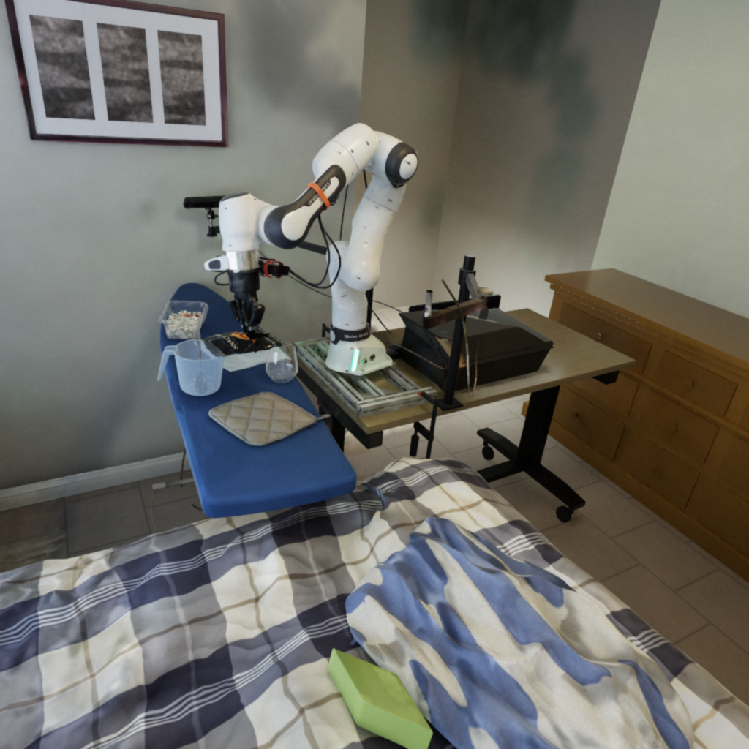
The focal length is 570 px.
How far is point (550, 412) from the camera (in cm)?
250.6
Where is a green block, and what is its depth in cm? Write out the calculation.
Location: (369, 694)
Opposite edges: (334, 680), (427, 722)
Size in pixels = sqrt((427 - 334)^2 + (722 - 680)^2) = 102 px
Real size ≈ 17.0 cm
Depth = focal length * real size / size in pixels = 570 * 17.0 / 102 = 95.0 cm
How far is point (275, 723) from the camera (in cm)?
91.1
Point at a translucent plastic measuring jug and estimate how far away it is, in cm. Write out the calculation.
Location: (201, 378)
Opposite edges: (161, 360), (222, 372)
Size in pixels = sqrt((222 - 161)^2 + (372 - 360)^2) = 62 px
Real size ≈ 15.9 cm
Depth = focal length * real size / size in pixels = 570 * 15.9 / 62 = 146.2 cm
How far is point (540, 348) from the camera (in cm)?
192.2
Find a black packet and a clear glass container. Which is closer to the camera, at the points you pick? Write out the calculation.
Black packet: pixel (244, 346), depth ≈ 140.4 cm
Clear glass container: pixel (282, 363), depth ≈ 158.7 cm
Comparison: 140.4 < 158.7
Closer: black packet
